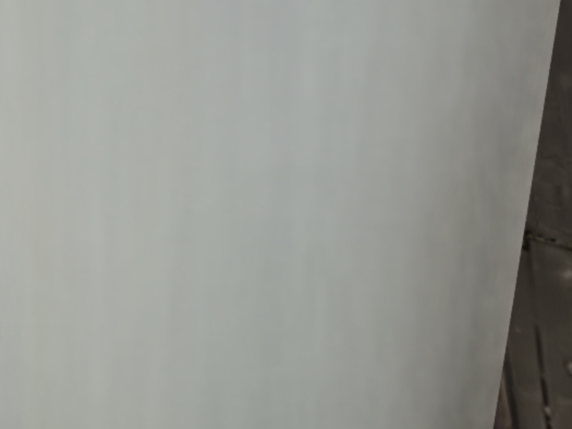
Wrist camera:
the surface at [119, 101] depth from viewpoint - 0.048 meters.
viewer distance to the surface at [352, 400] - 0.054 meters.
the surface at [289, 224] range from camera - 0.050 meters.
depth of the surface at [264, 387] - 0.052 meters.
